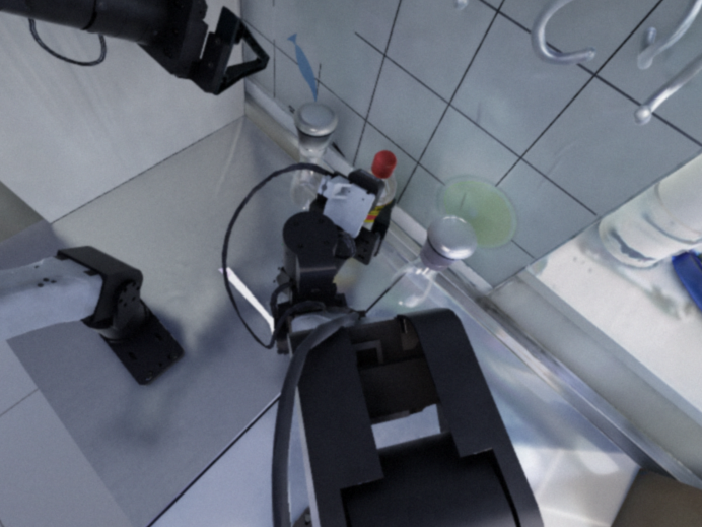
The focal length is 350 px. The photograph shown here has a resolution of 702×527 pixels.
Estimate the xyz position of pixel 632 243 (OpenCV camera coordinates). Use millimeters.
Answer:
(361, -26, 473)

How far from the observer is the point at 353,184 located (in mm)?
408

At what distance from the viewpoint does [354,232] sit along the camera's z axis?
442 mm

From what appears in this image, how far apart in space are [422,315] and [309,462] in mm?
91

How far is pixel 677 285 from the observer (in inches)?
19.56

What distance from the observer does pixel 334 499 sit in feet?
0.460

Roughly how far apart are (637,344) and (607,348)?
1.21 inches

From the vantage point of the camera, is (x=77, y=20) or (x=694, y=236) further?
(x=694, y=236)

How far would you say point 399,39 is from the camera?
1.300 feet

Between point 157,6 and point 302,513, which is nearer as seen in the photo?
point 157,6

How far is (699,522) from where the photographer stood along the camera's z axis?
425mm

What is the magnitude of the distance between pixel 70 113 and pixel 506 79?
534mm

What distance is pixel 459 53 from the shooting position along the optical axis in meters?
0.362

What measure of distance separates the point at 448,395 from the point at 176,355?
442 mm

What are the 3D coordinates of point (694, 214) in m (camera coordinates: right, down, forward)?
(0.378, -0.054, 0.410)

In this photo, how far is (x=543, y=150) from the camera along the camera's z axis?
367mm

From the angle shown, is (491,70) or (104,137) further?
(104,137)
